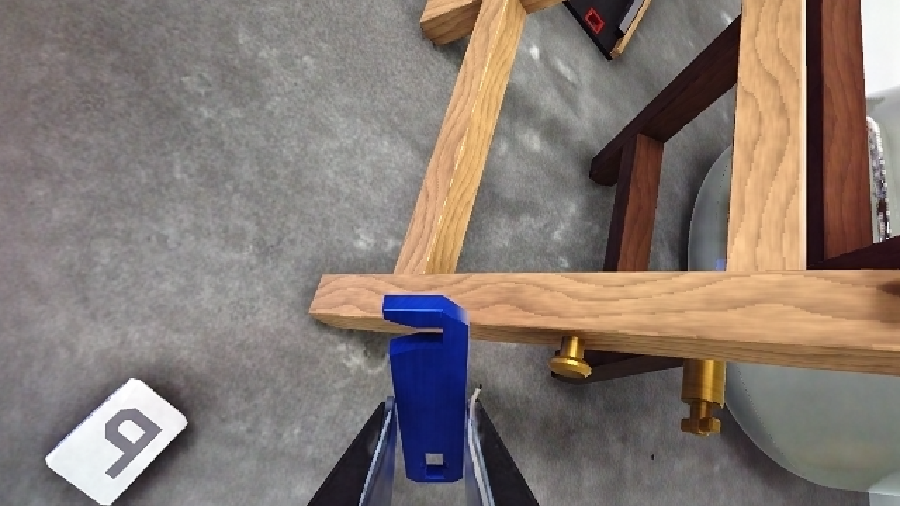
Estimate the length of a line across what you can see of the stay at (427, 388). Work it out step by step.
Real size ≈ 1.6 cm
Edges: (393, 388), (466, 388)
Apparent size = 466 - 393 = 73 px
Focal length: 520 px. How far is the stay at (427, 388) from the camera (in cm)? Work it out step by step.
Depth = focal length × real size / apparent size = 520 × 1.6 / 73 = 11.4 cm
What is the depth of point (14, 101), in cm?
16.2
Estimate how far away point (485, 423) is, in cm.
10.9
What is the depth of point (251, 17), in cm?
21.0
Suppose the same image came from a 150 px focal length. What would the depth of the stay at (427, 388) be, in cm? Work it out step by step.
Depth = focal length × real size / apparent size = 150 × 1.6 / 73 = 3.3 cm
